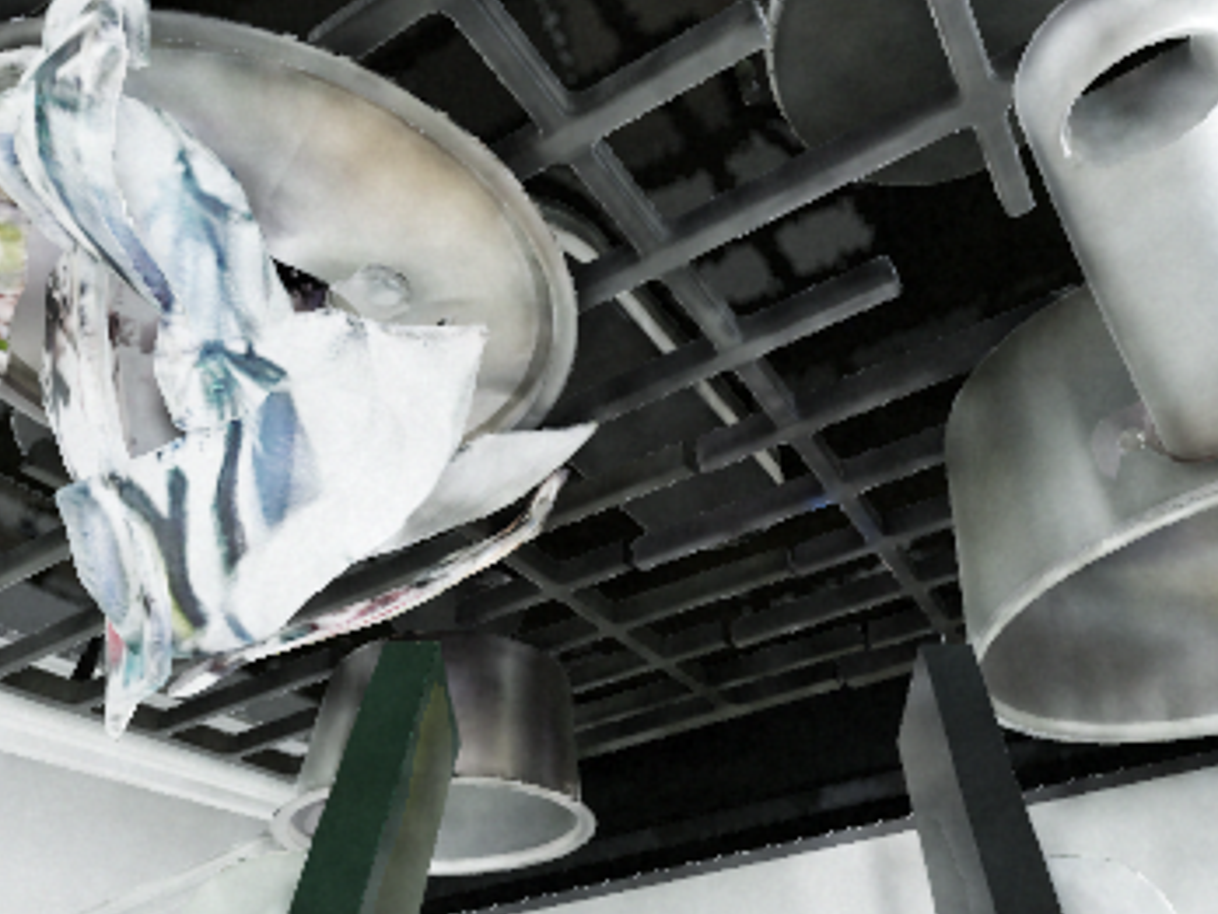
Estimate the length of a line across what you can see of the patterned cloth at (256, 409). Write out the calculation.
Physical size ~ 15.8 cm
Opposite edges: (42, 33), (377, 621)
Apparent size = sqrt((377 - 42)**2 + (621 - 33)**2) = 677 px
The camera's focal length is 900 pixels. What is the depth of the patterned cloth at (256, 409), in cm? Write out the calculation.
Depth = focal length * physical size / apparent size = 900 * 15.8 / 677 = 21.0 cm
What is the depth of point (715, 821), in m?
0.58
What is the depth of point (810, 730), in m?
0.58
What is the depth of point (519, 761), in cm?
42.2
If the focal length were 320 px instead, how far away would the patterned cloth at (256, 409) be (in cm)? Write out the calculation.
Depth = focal length * physical size / apparent size = 320 * 15.8 / 677 = 7.5 cm
